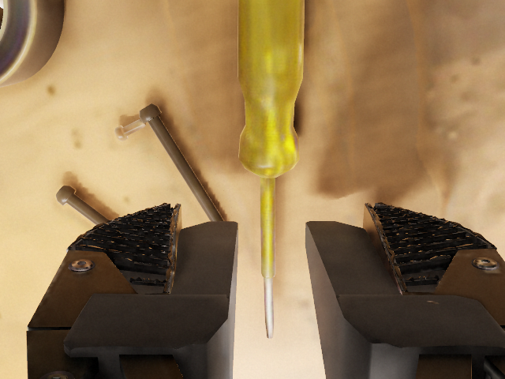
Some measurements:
| required lateral move for the short screw at [134, 126] | left |
| lateral correction for the point at [338, 193] | right |
| the point at [14, 309] alignment move from the gripper axis (metres) | left 0.098, down 0.047 |
| lateral move to align with the point at [134, 116] (metres) | left 0.045 |
| Vertical direction from the gripper's centerline to the short screw at [134, 126] in wrist view | up |
| Hand cam up/down from the gripper axis for the point at [134, 116] | up |
